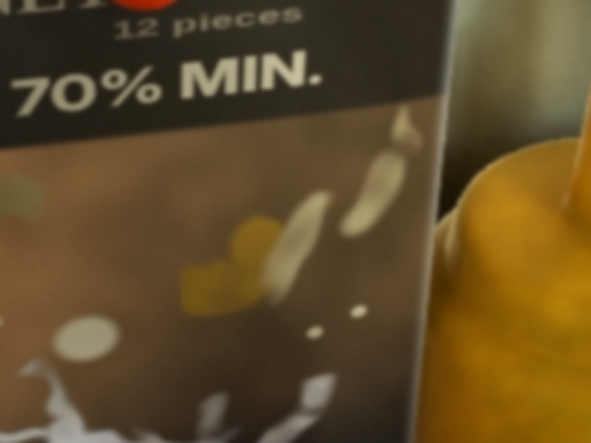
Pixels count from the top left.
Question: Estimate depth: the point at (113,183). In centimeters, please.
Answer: 16.3 centimetres.

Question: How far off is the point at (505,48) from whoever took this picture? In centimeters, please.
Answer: 19.4 centimetres.

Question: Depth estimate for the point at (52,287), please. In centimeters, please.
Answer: 16.7 centimetres.

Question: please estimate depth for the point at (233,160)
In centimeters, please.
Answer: 16.5 centimetres.

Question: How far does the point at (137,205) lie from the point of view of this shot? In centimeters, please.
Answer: 16.5 centimetres.

